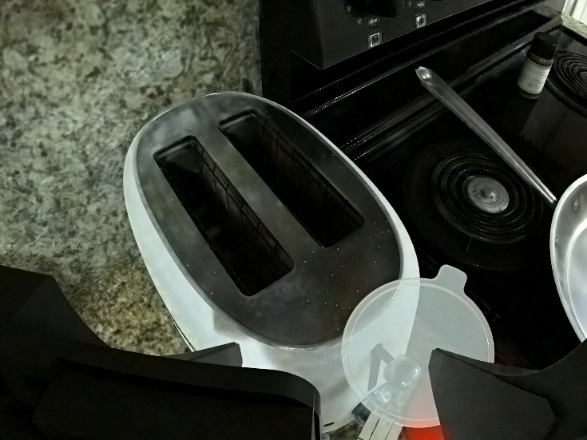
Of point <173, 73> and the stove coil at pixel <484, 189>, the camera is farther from the stove coil at pixel <484, 189>.
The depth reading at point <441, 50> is 49.7 cm.
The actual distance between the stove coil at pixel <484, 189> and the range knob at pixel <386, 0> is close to 25.1 cm.
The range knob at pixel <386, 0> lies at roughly 31.8 cm from the camera.
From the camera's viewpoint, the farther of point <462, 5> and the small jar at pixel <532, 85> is the small jar at pixel <532, 85>.
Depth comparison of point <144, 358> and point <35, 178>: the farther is point <35, 178>.
